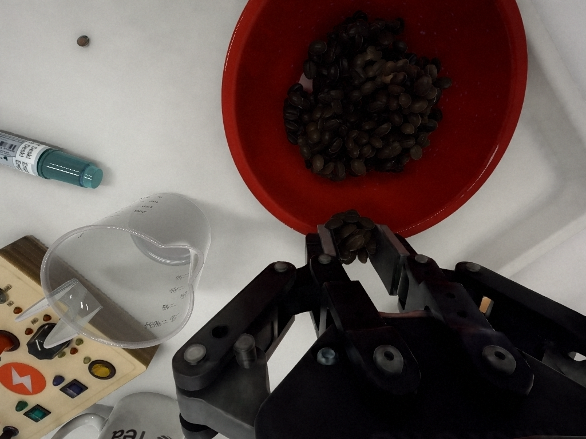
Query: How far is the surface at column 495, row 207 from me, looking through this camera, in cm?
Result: About 24.8 cm.
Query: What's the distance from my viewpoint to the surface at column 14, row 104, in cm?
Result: Maybe 21.0 cm.
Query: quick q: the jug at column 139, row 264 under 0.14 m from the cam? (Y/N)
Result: N
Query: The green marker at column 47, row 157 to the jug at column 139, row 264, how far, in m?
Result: My estimate is 0.098 m.
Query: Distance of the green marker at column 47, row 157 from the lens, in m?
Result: 0.206 m or so.
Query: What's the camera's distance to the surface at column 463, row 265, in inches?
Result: About 4.8 in from the camera.
